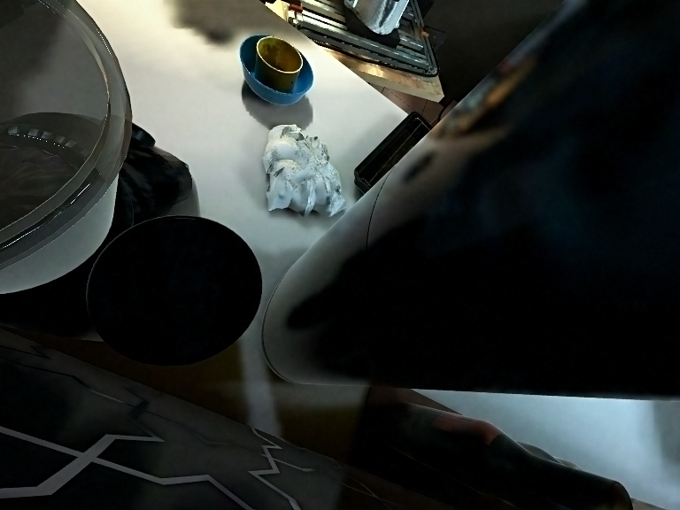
**Question:** Which object, the spot at pixel (592, 236) or the bottle seen at (492, 465), has more distance to the camera?
**Answer:** bottle seen at (492, 465)

**Question:** What is the depth value of the crumpled white bag seen at (320, 188) in millimetres?
**Answer:** 411

**Question:** What depth would a depth sensor at the camera report for the black disc seen at (193, 296) in millimetres?
**Answer:** 162

**Question:** the camera and the spot at pixel (614, 482) less than 400 mm apart?
**Answer:** yep

**Question:** Need to know the nearer one: the spot at pixel (274, 407) or the spot at pixel (583, 458).
**Answer:** spot at pixel (274, 407)

**Question:** From the camera, how far is the spot at pixel (280, 161) in millimetres?
**Answer:** 413

**Question:** Compared to the spot at pixel (313, 328), how much farther from the lens is the spot at pixel (266, 356) in millimetres?
**Answer:** 139

